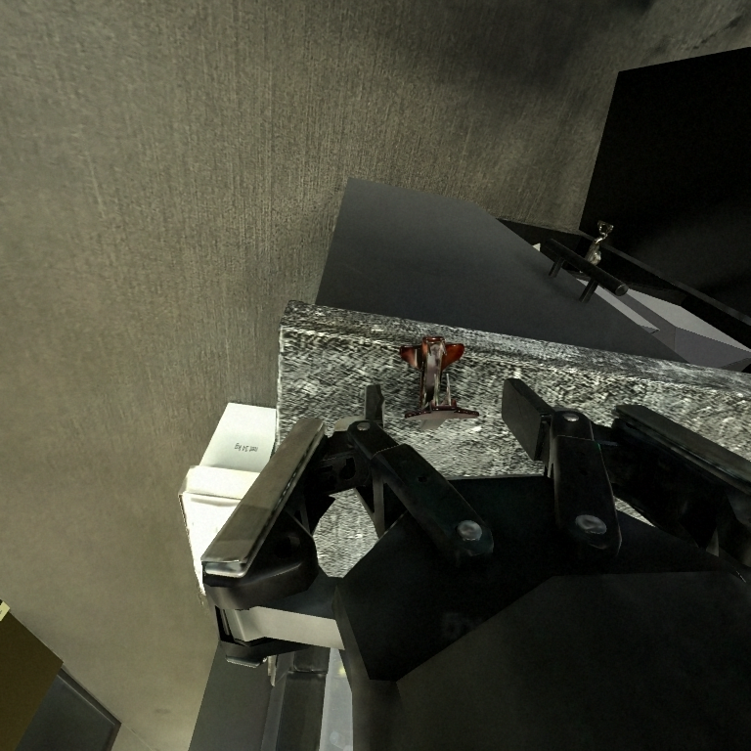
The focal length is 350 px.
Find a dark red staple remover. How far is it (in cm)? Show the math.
Location: (431, 372)
Opposite edges: (424, 336), (442, 422)
Apparent span = √((442 - 424)² + (422 - 336)²) = 88 px
Real span ≈ 4.7 cm
Depth = focal length · real span / apparent span = 350 · 4.7 / 88 = 18.7 cm
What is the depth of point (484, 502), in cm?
9.1
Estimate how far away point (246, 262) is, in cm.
102.1
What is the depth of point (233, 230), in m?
0.968
